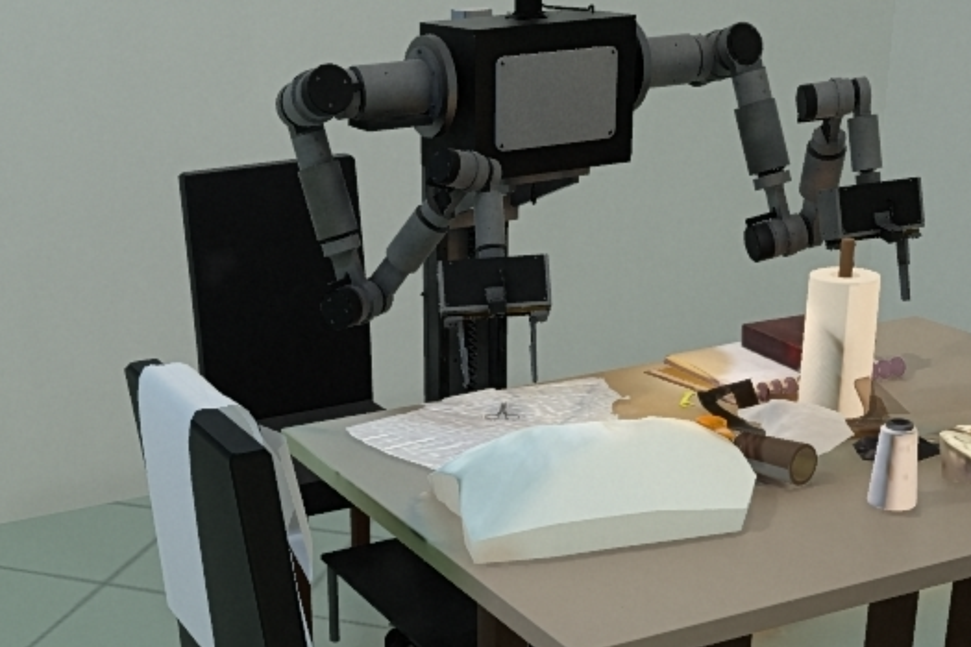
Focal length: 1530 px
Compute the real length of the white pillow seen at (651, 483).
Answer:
~39 centimeters
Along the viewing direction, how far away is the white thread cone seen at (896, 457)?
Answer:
~189 centimeters
